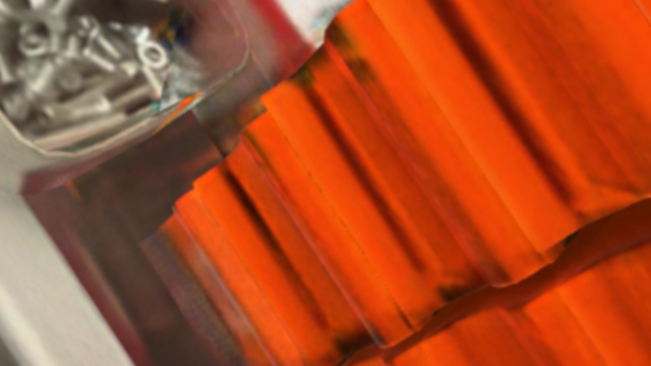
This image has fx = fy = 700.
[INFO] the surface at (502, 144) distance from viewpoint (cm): 14.5
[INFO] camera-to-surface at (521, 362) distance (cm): 16.4
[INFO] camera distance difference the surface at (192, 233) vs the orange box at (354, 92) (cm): 4.7
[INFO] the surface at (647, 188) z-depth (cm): 12.8
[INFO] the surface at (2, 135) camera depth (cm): 18.9
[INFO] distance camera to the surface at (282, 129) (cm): 17.9
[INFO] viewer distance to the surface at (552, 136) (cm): 14.0
